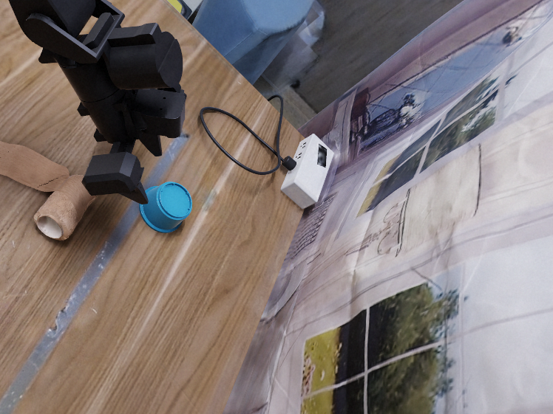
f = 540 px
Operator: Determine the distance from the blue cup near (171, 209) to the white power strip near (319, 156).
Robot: 37.1 centimetres
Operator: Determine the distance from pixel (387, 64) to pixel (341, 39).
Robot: 115.2 centimetres
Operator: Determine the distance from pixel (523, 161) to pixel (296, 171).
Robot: 50.3 centimetres
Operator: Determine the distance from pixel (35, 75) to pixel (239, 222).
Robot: 38.7 centimetres
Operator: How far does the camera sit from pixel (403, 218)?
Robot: 65.8 centimetres
